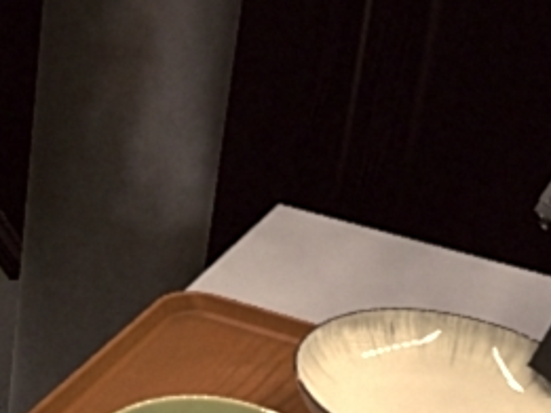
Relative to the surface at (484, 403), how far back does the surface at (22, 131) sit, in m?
1.63 m.
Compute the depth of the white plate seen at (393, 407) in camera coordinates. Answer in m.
0.77 m.
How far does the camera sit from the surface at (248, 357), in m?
0.88 m.
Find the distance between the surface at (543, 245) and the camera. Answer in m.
2.08 m.
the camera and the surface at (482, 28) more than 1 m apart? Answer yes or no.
Yes.
